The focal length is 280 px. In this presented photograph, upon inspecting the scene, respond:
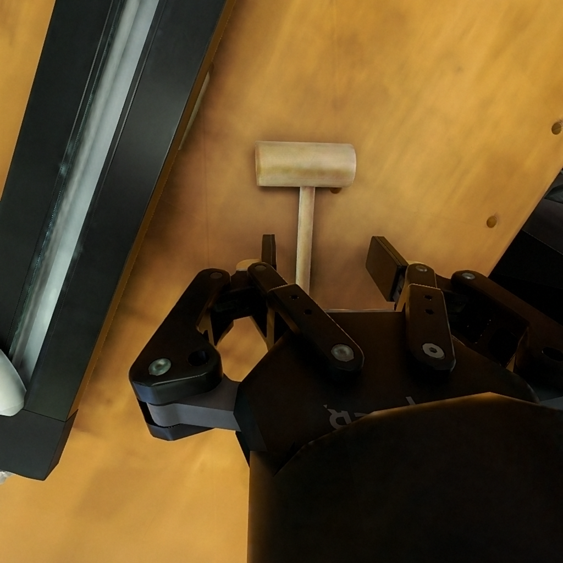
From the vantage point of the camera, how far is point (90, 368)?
17.4 cm

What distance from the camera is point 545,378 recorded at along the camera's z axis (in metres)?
0.081

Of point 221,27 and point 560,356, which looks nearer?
point 560,356

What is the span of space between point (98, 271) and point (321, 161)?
14.6cm

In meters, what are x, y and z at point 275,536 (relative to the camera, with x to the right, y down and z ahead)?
(-0.001, 0.039, 0.042)

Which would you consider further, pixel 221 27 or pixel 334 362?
pixel 221 27

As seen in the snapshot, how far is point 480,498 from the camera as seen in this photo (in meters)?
0.031

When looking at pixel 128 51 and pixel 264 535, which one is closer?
pixel 264 535

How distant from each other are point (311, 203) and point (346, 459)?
17.0cm

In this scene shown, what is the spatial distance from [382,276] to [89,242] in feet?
0.524

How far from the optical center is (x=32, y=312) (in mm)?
161

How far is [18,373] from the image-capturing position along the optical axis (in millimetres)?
173

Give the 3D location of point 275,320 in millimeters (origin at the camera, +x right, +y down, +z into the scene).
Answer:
(-2, 14, 100)

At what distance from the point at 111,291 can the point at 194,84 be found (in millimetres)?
118

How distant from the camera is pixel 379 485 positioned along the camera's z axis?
36 millimetres

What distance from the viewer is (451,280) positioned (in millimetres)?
122

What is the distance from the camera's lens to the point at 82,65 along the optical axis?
0.429 ft
